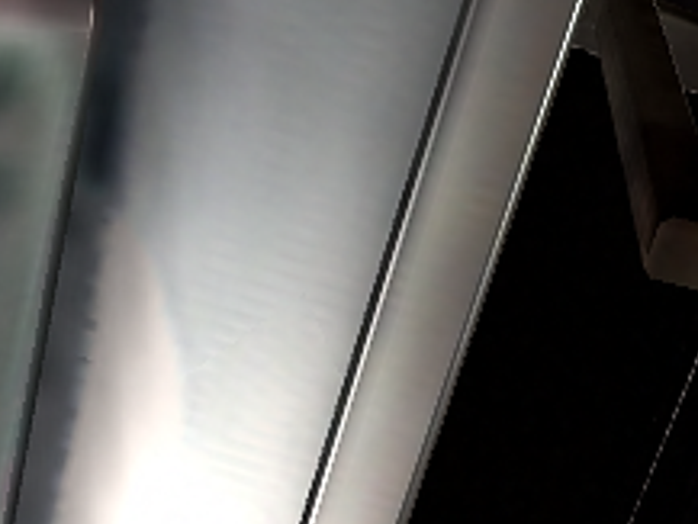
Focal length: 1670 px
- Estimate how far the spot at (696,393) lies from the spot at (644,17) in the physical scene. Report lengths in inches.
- Around 12.1 in.
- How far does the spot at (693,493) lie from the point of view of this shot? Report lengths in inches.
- It's 36.2 in away.
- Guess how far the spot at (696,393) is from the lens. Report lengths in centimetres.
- It's 100.8 cm away.
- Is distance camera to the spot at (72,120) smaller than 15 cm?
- no
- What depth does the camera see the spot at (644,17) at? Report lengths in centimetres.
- Roughly 78.0 cm.
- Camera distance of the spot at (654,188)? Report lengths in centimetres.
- Close to 60.5 cm.
